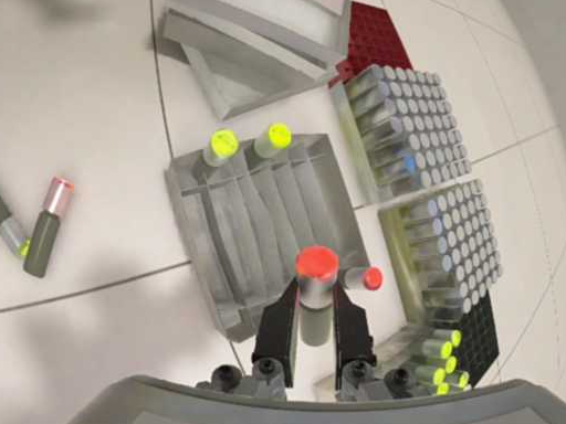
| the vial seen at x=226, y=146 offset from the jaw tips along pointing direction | 67 millimetres |
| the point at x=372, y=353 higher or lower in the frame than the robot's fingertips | lower |
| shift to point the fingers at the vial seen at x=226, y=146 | left 61 millimetres, up 54 millimetres |
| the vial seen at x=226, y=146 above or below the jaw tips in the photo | above |
